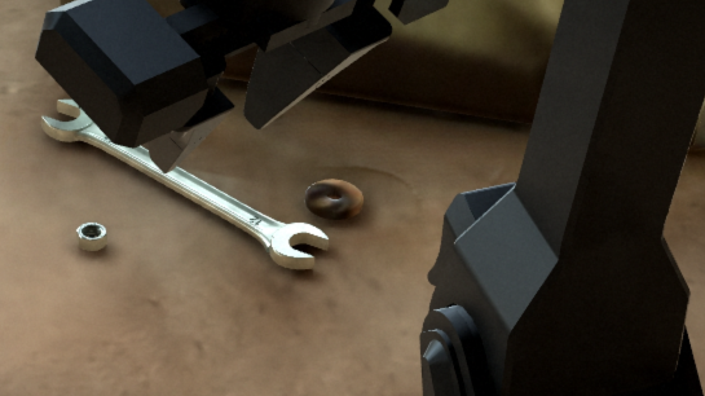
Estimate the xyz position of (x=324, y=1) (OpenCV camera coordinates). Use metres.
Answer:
(-0.011, -0.078, 1.000)

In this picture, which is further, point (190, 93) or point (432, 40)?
point (432, 40)

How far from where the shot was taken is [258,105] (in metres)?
1.094

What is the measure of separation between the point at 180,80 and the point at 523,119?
0.249m

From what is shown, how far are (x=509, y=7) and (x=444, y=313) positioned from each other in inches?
12.95

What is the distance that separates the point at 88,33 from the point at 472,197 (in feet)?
0.655

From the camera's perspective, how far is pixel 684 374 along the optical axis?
33.68 inches

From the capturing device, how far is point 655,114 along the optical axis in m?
0.769

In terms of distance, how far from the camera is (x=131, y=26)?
976mm

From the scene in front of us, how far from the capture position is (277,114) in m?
1.089

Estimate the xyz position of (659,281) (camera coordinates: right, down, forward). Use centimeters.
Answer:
(10.0, 2.7, 82.5)

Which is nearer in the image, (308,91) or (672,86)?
(672,86)

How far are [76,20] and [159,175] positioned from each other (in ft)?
0.498

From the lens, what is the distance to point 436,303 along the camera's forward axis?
0.859 metres

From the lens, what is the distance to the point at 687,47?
0.753 m

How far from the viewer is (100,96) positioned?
3.167ft

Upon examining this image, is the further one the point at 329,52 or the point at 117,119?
the point at 329,52
